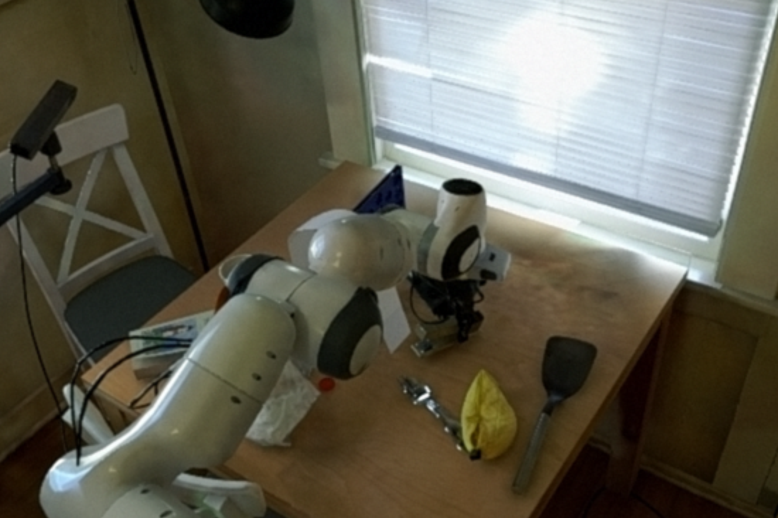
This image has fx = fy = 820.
Query: What's the minimum gripper opening that fits around the yellow pouch? Answer in metres.
Result: 0.1
Query: depth check: the chair at pixel <157, 276> vs the yellow pouch, which is farther
Result: chair
